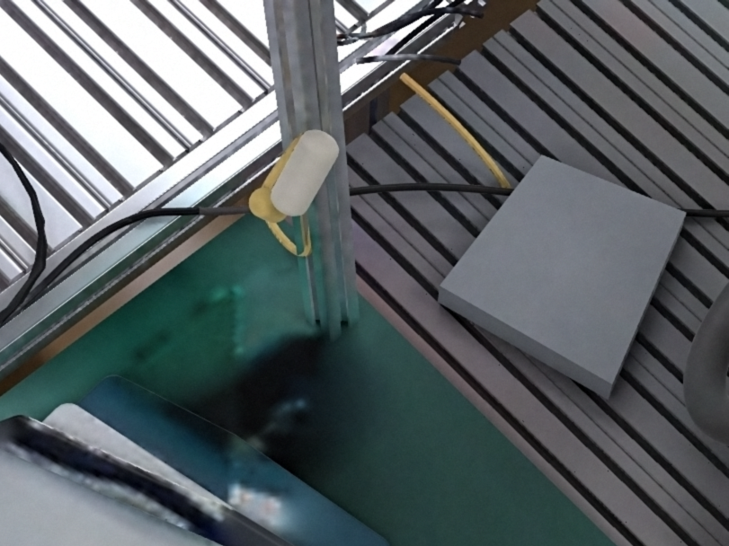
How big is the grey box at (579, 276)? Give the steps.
Actual size: about 13.7 cm
Endpoints: (480, 234), (648, 306)
Size in the image = sqrt((648 - 480)^2 + (306 - 234)^2) = 183 px
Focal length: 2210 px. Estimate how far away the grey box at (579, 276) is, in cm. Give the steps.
Distance from the camera = focal length * actual size / size in the image = 2210 * 13.7 / 183 = 165.4 cm
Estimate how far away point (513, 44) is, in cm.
176.8
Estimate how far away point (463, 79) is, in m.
1.765
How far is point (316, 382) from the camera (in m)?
1.637
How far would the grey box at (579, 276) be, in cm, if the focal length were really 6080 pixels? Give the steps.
Distance from the camera = focal length * actual size / size in the image = 6080 * 13.7 / 183 = 455.2 cm
